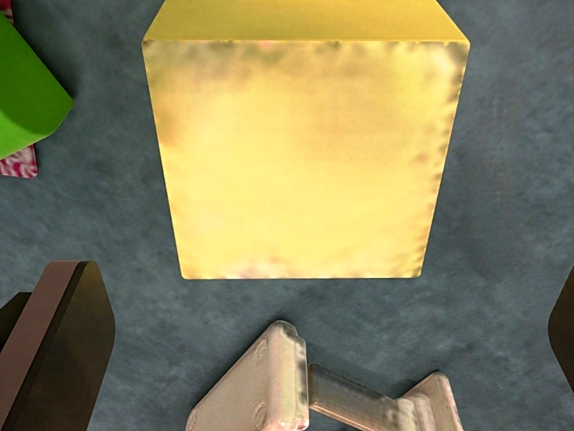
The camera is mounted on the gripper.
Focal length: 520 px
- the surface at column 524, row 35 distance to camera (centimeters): 18
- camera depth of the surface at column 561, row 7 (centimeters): 18
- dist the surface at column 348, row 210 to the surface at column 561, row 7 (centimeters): 11
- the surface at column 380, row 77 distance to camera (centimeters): 11
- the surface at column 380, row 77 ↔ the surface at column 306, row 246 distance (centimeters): 5
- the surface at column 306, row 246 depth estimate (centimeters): 14
